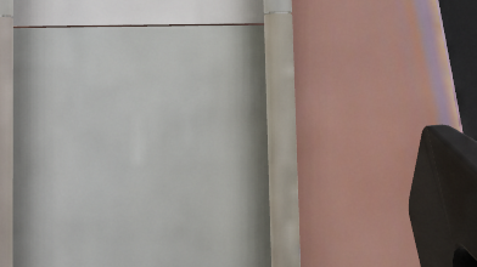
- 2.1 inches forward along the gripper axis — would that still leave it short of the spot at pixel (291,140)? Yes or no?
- No.
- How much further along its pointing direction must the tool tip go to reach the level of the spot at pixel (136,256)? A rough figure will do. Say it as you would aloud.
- One inch.
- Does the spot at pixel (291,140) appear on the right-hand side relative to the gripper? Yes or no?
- Yes.
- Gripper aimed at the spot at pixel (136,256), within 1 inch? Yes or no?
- No.
